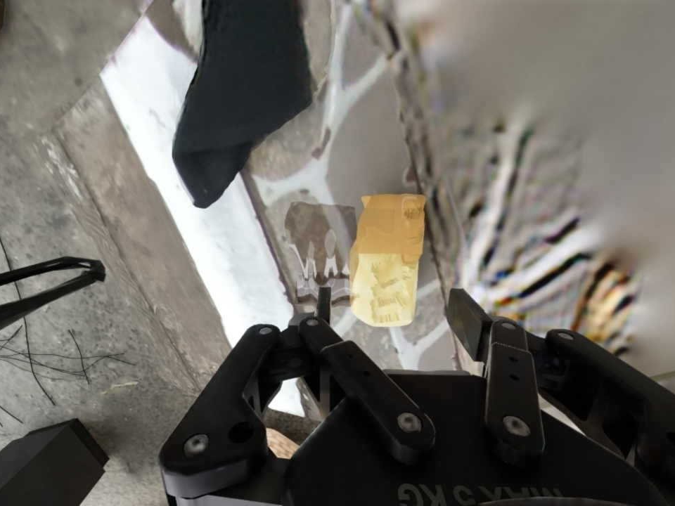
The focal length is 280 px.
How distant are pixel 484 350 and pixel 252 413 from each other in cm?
10.1

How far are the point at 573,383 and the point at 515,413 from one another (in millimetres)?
68

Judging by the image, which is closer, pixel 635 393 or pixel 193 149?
pixel 635 393

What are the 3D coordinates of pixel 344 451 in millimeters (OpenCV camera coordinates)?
(2, 47, 67)

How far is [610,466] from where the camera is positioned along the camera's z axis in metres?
0.065

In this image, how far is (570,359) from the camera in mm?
103

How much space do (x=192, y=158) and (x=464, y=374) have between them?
0.204 metres

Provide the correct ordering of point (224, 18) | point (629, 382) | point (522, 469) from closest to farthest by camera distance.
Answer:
1. point (522, 469)
2. point (629, 382)
3. point (224, 18)

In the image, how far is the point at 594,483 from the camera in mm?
62

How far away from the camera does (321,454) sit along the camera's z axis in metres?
0.066

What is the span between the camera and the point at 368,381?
0.080 m

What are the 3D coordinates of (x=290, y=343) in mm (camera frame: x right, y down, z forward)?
(-19, 36, 112)

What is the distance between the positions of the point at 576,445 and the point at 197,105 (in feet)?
0.768

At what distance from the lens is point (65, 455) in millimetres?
444

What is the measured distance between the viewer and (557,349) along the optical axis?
10.7 cm

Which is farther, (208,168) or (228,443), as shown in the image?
(208,168)

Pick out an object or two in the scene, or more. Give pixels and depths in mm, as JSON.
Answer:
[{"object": "dark cloth", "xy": [254, 65], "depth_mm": 166}]

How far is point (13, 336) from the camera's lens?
1.405ft
